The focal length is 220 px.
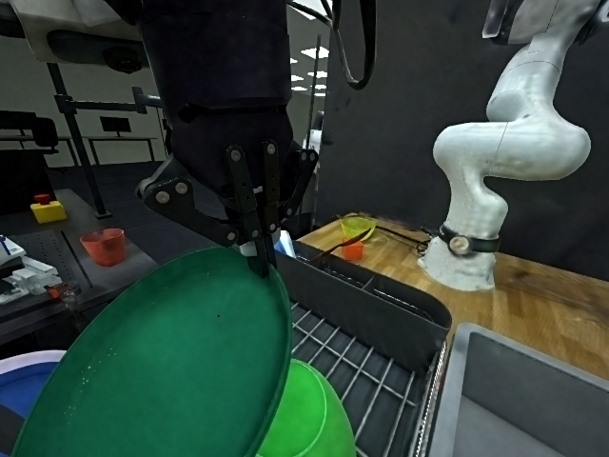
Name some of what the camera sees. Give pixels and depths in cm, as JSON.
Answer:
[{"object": "red container", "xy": [96, 244], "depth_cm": 54.2}, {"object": "cutlery caddy", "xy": [408, 327], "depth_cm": 28.5}, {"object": "stop button", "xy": [53, 208], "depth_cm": 81.1}]

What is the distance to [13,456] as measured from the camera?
12.9 cm

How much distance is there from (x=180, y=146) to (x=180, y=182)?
1.8 centimetres

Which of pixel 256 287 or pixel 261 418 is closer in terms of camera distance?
pixel 261 418

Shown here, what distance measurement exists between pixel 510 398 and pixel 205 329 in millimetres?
394

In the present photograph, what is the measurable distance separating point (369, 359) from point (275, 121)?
1.146ft

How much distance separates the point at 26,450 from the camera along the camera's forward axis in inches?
5.27

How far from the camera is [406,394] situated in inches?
11.18

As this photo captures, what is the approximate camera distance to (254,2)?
0.094 meters

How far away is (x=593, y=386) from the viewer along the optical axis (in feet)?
0.788

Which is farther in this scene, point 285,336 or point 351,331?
point 351,331

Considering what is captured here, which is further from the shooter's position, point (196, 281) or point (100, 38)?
point (196, 281)

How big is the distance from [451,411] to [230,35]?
12.80 inches

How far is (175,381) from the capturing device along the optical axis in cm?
15.5

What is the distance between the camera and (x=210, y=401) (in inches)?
5.54

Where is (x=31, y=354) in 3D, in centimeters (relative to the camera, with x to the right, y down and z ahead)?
(-42.3, 19.6, 34.6)

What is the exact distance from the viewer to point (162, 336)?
0.185 meters

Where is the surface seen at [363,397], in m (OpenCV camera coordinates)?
(0.078, 0.221, 0.292)
